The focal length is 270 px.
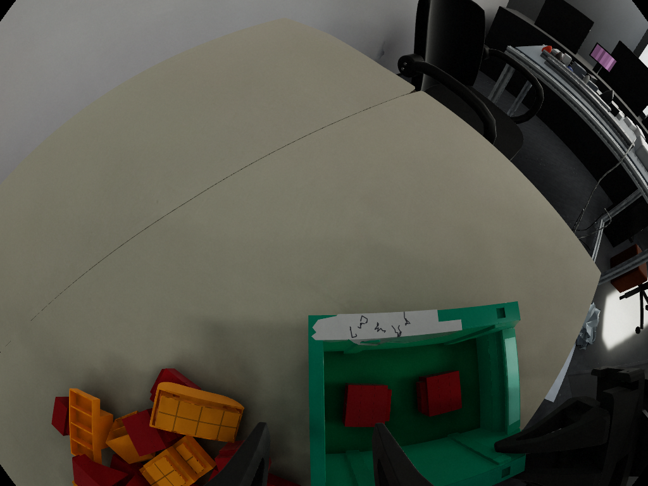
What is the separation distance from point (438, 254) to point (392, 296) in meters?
0.063

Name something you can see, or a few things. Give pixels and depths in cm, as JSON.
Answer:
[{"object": "long grey table", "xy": [603, 118], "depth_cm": 59.2}, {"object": "yellow studded block", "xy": [193, 460], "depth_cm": 13.3}, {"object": "red block", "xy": [441, 394], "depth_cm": 16.8}, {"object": "large yellow block", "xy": [167, 415], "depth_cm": 13.0}]

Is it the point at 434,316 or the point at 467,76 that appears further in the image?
the point at 467,76

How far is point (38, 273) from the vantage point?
0.648 feet

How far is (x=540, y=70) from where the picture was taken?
2.210ft

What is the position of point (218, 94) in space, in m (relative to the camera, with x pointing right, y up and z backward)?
(-0.149, 0.209, -0.322)

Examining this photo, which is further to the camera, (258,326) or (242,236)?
(242,236)

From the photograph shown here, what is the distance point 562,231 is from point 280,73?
46.0cm

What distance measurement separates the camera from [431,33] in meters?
0.602

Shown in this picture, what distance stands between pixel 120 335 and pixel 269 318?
0.474ft

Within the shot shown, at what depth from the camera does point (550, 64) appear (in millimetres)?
690

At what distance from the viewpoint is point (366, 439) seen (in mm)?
167

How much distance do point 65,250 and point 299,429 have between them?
317mm

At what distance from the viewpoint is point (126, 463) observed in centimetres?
12.8

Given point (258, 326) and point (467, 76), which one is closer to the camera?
point (258, 326)

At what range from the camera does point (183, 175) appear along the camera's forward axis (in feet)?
0.853

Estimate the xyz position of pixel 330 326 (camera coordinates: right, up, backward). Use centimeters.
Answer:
(0.3, -4.2, -13.2)

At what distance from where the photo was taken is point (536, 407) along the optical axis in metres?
0.175
